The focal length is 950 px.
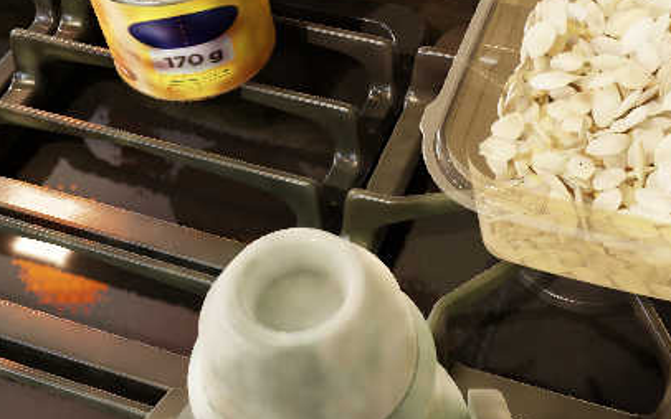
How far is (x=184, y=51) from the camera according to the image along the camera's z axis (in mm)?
455

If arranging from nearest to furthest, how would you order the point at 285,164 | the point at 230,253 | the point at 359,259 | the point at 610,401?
the point at 359,259 → the point at 610,401 → the point at 230,253 → the point at 285,164

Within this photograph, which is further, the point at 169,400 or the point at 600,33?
the point at 600,33

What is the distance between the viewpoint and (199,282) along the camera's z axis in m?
0.41

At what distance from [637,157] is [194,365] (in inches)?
10.29

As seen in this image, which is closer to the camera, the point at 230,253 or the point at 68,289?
the point at 230,253

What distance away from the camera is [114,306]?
1.569 feet

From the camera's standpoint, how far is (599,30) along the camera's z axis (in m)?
0.43

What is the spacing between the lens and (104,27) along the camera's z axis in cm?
46.5

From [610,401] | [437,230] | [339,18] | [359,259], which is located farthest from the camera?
[339,18]

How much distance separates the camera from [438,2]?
1.965 ft

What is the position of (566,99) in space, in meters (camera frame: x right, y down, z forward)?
(0.103, -0.049, 0.420)

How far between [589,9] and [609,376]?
168mm

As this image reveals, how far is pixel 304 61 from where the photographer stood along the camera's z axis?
57.6 centimetres

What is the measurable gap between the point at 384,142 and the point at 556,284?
0.13 metres

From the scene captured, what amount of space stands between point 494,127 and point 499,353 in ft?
0.37

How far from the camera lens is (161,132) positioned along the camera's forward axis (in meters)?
0.55

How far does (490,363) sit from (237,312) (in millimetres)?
328

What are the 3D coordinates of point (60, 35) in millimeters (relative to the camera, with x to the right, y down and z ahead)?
(-159, -100, 569)

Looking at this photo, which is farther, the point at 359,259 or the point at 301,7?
the point at 301,7

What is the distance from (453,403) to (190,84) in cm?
33.7

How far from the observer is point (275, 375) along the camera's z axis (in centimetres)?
12.2

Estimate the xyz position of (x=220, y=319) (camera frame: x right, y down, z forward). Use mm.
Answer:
(-15, 15, 126)
